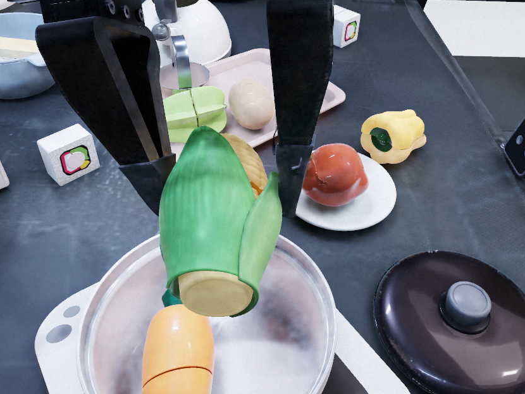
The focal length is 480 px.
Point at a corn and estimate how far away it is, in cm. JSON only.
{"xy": [210, 270], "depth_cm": 14.6}
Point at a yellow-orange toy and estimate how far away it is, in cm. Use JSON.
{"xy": [386, 131], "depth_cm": 42.8}
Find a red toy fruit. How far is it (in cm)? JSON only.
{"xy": [333, 184], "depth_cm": 36.6}
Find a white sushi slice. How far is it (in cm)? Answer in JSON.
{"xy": [68, 157], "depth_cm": 39.8}
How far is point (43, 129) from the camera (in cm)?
46.4
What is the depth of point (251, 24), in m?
0.671
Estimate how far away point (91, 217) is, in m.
0.381
